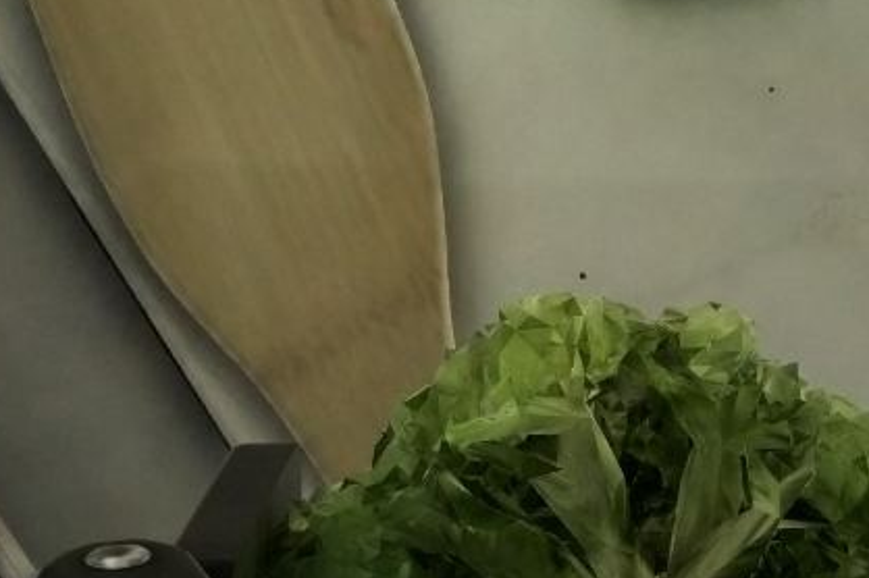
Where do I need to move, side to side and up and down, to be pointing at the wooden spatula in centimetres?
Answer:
left 5.9 centimetres; up 2.2 centimetres
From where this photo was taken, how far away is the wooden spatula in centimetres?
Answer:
approximately 30.9 centimetres
